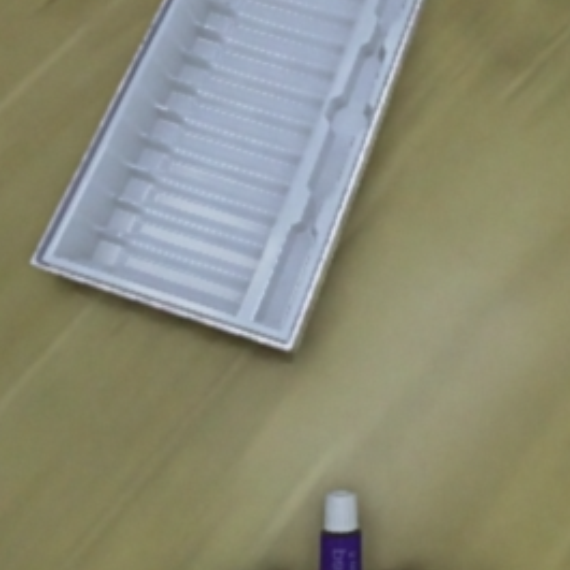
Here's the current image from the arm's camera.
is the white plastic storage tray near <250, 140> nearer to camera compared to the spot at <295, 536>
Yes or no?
no
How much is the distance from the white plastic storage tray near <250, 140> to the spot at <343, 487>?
136 mm
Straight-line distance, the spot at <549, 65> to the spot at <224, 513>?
219 mm
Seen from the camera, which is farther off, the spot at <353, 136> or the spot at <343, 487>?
the spot at <353, 136>
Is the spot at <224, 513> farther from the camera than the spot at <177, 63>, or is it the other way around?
the spot at <177, 63>
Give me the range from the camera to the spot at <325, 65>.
186 mm
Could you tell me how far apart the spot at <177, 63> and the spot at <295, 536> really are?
188 mm
